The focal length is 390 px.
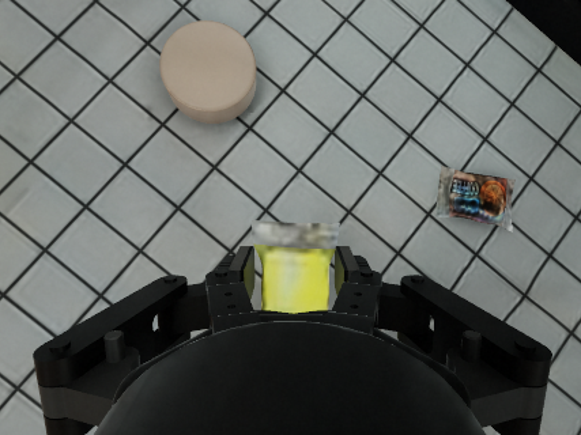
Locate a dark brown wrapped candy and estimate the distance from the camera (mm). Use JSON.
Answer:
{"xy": [464, 200], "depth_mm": 285}

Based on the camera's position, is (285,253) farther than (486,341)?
Yes

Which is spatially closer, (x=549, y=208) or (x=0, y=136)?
(x=0, y=136)

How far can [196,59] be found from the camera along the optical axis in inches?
10.11

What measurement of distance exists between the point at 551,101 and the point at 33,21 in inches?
15.53

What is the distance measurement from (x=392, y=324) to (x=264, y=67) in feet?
0.707

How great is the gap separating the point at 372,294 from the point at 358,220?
6.50 inches

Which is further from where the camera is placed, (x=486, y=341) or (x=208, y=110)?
(x=208, y=110)

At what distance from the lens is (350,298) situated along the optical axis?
0.390ft

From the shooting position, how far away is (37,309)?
0.841 feet

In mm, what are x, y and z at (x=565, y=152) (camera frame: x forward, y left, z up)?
(305, -220, 52)

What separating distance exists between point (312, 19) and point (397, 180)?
0.455 ft

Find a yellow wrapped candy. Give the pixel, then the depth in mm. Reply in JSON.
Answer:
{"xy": [298, 245], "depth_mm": 192}

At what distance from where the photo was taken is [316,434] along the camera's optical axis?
40 mm

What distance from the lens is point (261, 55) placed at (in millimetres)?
288

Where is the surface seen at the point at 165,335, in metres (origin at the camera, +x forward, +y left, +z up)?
(0.146, 0.047, -0.044)

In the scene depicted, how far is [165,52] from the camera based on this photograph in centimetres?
25.5

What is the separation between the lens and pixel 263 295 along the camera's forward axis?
19.7 centimetres

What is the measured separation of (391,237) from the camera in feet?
0.934
